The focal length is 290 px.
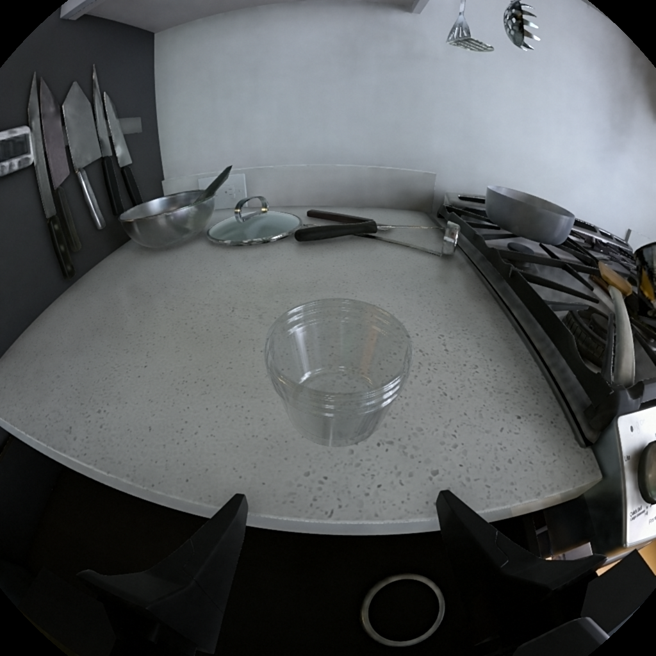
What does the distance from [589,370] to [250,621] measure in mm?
397

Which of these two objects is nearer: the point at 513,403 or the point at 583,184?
the point at 513,403

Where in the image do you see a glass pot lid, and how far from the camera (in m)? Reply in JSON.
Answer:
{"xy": [264, 232], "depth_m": 0.436}

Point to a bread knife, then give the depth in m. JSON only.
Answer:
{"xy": [54, 220], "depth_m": 0.285}

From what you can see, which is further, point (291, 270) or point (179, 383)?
point (291, 270)

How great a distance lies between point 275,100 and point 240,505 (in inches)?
27.60

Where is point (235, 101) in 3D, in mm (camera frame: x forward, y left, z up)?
(490, 210, 514)

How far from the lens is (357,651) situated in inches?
6.04

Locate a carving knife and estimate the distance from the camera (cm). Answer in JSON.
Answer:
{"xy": [107, 172], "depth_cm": 38.0}

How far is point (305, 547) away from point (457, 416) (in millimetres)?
225

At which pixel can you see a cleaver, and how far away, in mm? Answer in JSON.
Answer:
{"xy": [80, 143], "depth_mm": 293}

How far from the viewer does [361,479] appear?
15.4cm

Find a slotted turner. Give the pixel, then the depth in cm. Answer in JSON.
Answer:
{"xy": [487, 48], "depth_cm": 29.2}

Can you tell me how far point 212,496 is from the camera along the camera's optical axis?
141 mm

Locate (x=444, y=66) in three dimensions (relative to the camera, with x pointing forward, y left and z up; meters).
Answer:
(0.409, -0.256, 0.573)

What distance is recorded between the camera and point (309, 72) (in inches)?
17.64

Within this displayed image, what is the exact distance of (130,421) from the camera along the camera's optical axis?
0.176 metres

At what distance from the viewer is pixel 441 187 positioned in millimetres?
595

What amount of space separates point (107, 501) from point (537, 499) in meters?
0.476

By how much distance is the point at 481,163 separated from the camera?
54.3cm

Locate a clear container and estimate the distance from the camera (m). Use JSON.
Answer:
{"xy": [328, 349], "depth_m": 0.210}

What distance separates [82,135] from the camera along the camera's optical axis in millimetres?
292

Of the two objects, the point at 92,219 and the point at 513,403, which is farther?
the point at 92,219
